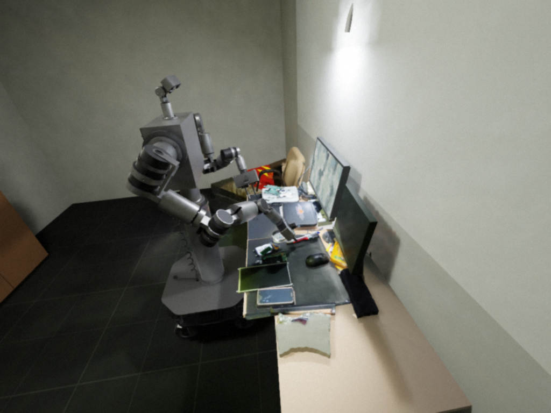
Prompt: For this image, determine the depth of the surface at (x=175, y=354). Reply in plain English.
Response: Roughly 157 centimeters from the viewpoint.

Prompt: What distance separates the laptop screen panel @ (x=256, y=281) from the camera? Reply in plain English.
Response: About 109 centimeters from the camera.

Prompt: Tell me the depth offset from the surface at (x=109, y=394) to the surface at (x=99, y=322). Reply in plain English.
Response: 41 centimeters more distance.

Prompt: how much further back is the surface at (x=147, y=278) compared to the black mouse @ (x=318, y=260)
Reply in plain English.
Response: The gap is 102 centimeters.

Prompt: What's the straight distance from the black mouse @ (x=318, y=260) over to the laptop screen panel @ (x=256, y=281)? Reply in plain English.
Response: About 31 centimeters, straight-line.

